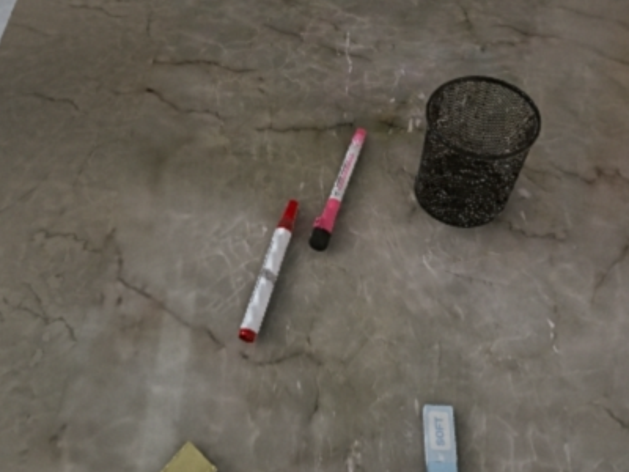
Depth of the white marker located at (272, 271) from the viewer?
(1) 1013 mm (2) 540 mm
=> (2) 540 mm
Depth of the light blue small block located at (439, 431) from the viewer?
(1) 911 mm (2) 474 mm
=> (2) 474 mm
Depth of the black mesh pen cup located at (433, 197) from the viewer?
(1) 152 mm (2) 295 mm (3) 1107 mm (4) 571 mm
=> (4) 571 mm
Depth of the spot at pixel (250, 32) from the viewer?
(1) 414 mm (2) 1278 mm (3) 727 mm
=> (3) 727 mm
